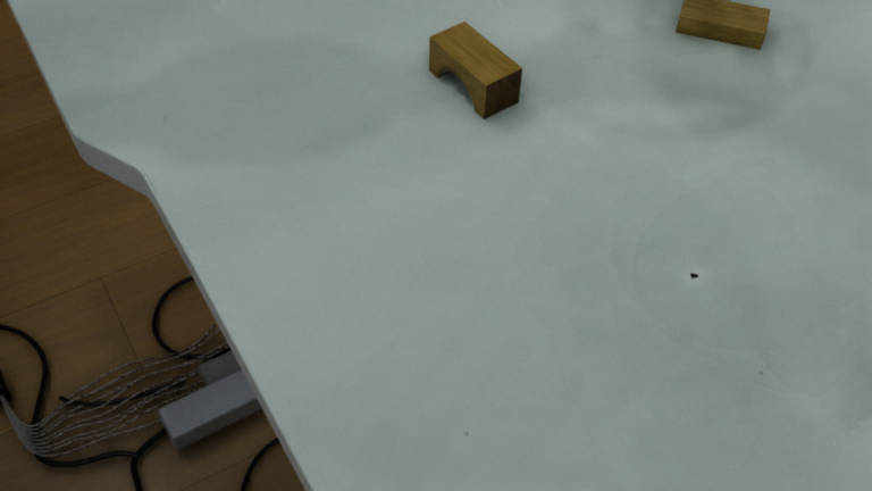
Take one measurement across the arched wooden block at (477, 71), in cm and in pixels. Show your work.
True size ≈ 6.8 cm
Edge pixels: (435, 34), (514, 104)
Size in the image = sqrt((514 - 435)^2 + (104 - 34)^2) = 106 px
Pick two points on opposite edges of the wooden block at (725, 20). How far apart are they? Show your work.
True size ≈ 5.8 cm
Edge pixels: (680, 12), (766, 29)
Size in the image = sqrt((766 - 680)^2 + (29 - 12)^2) = 88 px
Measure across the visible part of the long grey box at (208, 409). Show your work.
True size ≈ 6.1 cm
Edge pixels: (199, 390), (219, 430)
Size in the image = sqrt((219 - 199)^2 + (430 - 390)^2) = 45 px
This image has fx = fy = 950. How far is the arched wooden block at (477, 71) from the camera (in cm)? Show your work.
Distance = focal length * true size / size in the image = 950 * 6.8 / 106 = 60.9 cm
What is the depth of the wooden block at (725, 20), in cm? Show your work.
Distance = focal length * true size / size in the image = 950 * 5.8 / 88 = 62.6 cm
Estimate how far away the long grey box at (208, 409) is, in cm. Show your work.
Distance = focal length * true size / size in the image = 950 * 6.1 / 45 = 128.8 cm
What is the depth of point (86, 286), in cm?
147.0
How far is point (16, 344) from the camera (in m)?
1.400
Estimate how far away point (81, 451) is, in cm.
128.9
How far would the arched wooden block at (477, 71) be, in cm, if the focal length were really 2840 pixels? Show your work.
Distance = focal length * true size / size in the image = 2840 * 6.8 / 106 = 182.2 cm
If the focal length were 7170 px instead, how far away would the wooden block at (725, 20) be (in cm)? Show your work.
Distance = focal length * true size / size in the image = 7170 * 5.8 / 88 = 472.6 cm
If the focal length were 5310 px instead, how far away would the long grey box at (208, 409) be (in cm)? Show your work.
Distance = focal length * true size / size in the image = 5310 * 6.1 / 45 = 719.8 cm
